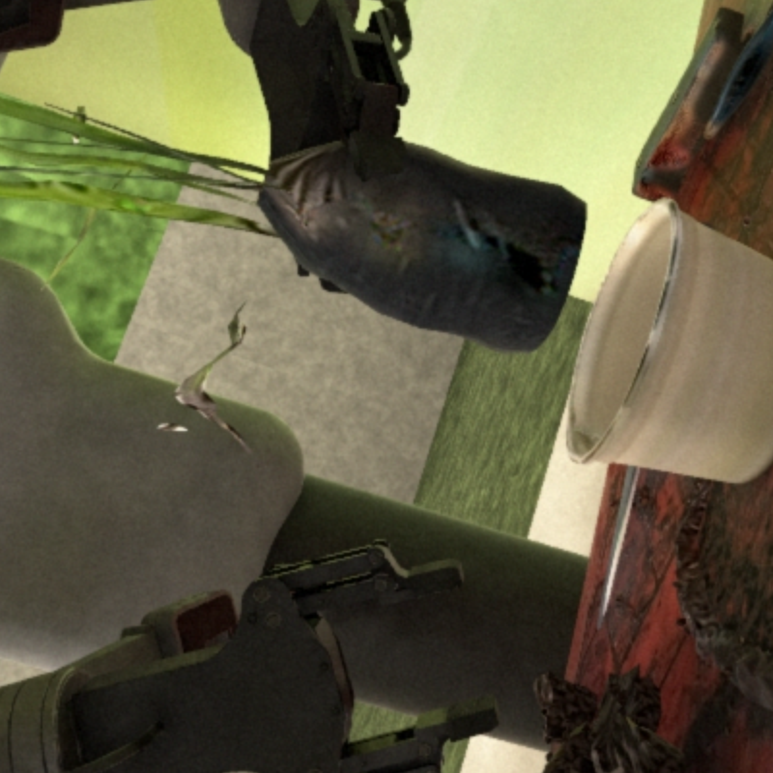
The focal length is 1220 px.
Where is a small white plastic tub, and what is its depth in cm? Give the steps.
Location: (673, 375)
Endpoints: (661, 471), (737, 241)
Size in the image = sqrt((737 - 661)**2 + (471 - 241)**2) = 242 px
True size ~ 8.7 cm
Depth = focal length * true size / size in the image = 1220 * 8.7 / 242 = 43.9 cm
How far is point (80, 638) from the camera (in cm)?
67.7
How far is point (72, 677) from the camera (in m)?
0.455
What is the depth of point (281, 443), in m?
0.729
